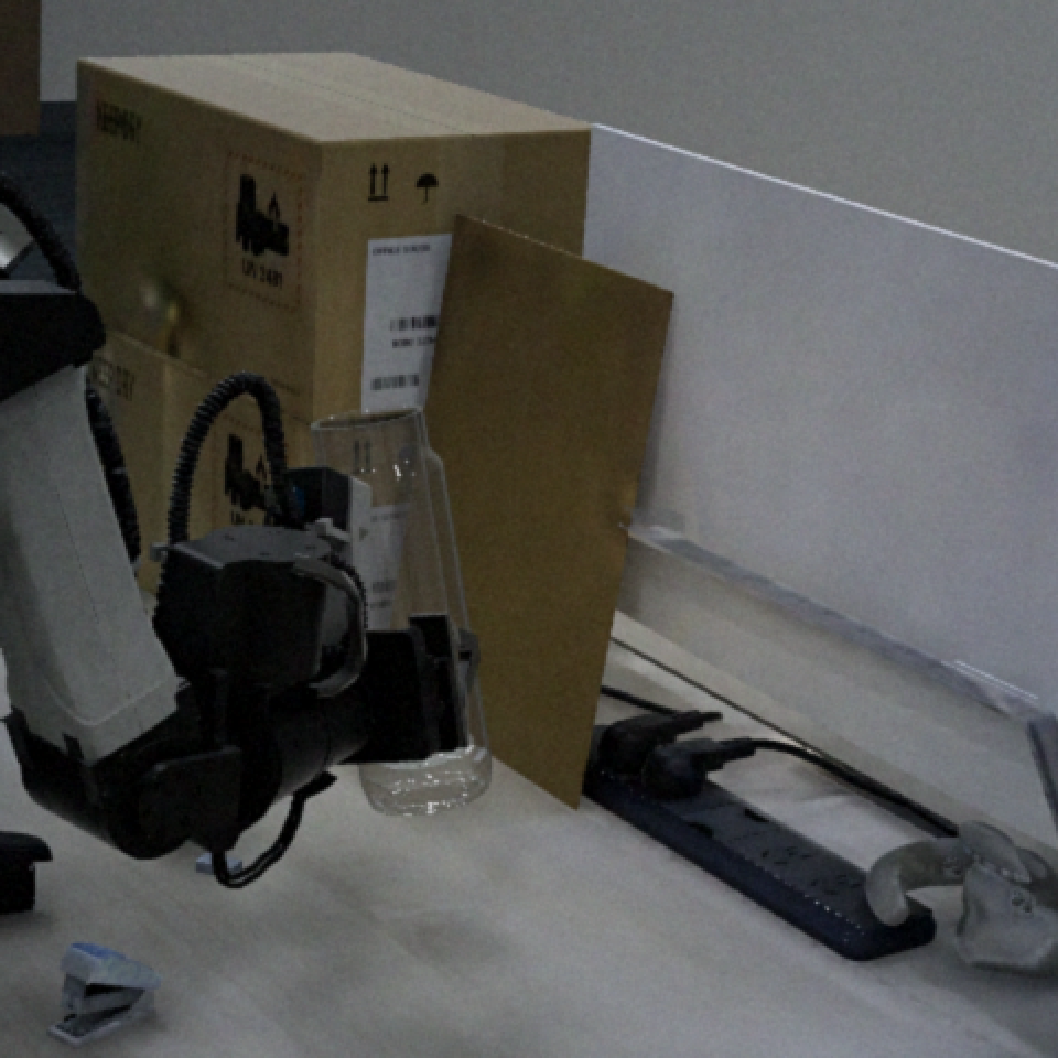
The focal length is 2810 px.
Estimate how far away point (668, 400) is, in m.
1.569
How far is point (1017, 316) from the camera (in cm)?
134.4
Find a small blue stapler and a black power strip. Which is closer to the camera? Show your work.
Small blue stapler: pixel (98, 1001), depth ≈ 131.4 cm
Black power strip: pixel (728, 843), depth ≈ 154.9 cm
Depths: 131.4 < 154.9
Closer: small blue stapler
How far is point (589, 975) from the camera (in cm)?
142.0
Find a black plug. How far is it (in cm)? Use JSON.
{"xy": [662, 768], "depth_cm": 159.5}
